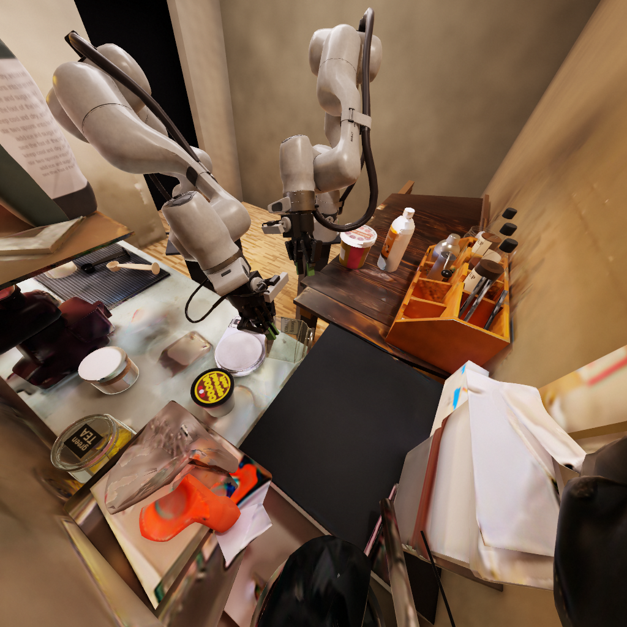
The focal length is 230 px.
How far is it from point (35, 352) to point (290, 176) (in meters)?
0.77

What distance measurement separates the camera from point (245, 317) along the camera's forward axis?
0.53 metres

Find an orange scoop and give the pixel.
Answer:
(184, 511)

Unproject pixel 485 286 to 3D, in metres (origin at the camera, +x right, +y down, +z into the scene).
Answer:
(0.424, -0.066, 0.578)

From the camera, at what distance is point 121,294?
83.8cm

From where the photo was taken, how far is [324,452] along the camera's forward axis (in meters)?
0.48

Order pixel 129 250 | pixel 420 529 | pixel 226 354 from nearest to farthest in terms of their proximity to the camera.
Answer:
pixel 420 529 < pixel 226 354 < pixel 129 250

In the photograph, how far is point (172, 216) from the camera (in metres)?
0.41

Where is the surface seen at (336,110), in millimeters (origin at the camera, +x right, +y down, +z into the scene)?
(63, -554, 640)

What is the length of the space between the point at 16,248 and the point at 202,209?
0.854ft

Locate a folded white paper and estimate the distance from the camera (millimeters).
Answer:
[241, 530], 380 millimeters

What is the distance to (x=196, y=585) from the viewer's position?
0.34m

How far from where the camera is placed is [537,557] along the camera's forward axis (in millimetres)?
220

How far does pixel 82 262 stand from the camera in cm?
92.8

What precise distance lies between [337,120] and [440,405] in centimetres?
99.7

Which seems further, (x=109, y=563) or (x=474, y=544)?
(x=109, y=563)

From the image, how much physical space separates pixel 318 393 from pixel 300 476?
17.1 cm

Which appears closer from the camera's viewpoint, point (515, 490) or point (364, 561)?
point (515, 490)

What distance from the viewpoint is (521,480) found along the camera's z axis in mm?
256
